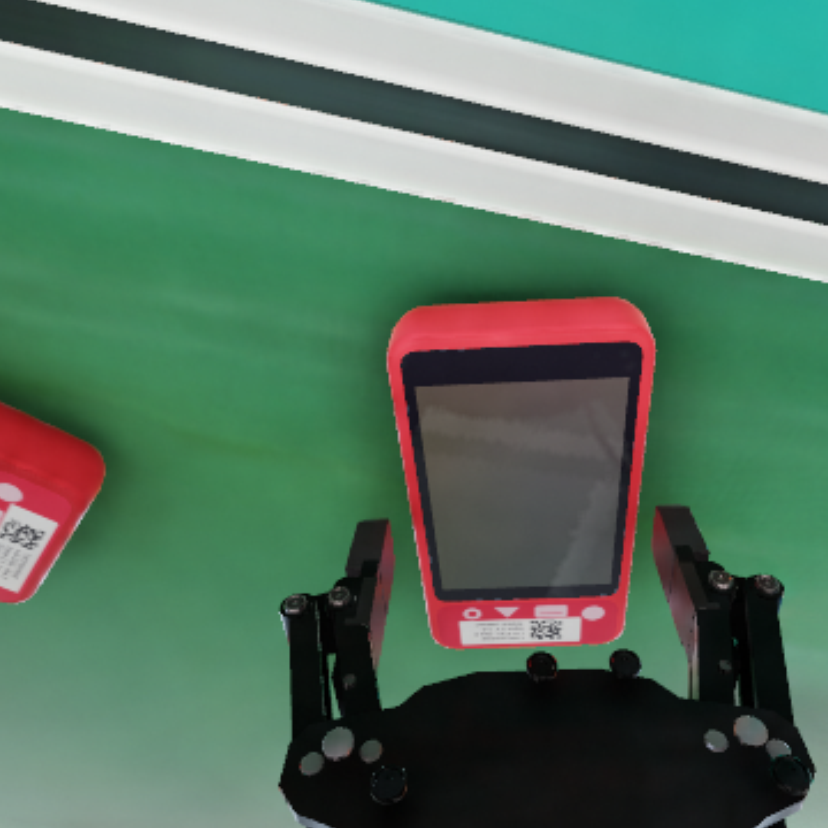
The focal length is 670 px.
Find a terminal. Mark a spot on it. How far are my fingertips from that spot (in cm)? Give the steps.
Where the fingertips would meet: at (522, 532), depth ≈ 18.2 cm
Terminal: at (511, 428), depth ≈ 16.4 cm
Forward = object depth - fingertip depth = 16.4 - 18.2 = -1.8 cm
Right of the fingertips ≈ -0.4 cm
Down from the fingertips ≈ -2.9 cm
Total distance = √(forward² + right² + down²) = √((-1.8)² + (-0.4)² + (-2.9)²) = 3.4 cm
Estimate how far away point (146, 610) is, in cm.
24.1
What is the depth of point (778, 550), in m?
0.222
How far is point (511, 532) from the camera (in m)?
0.185
